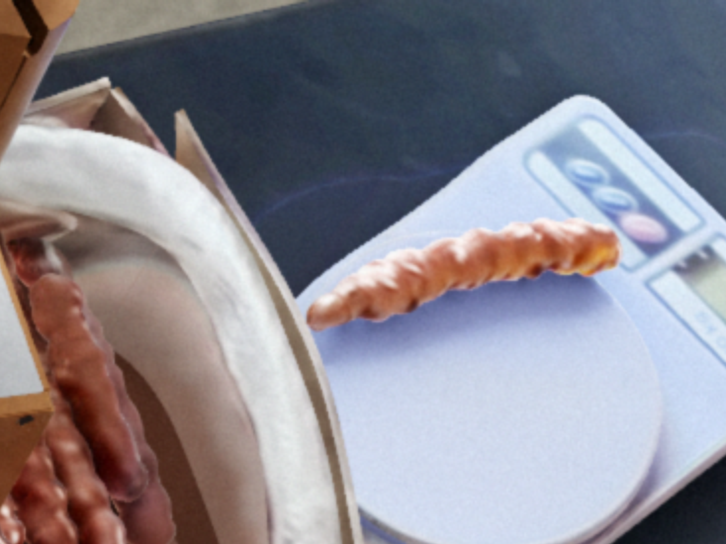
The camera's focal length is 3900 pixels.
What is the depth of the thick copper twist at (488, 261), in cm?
147.4
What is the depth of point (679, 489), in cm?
144.9
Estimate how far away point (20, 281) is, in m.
1.330
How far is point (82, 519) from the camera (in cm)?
125.5
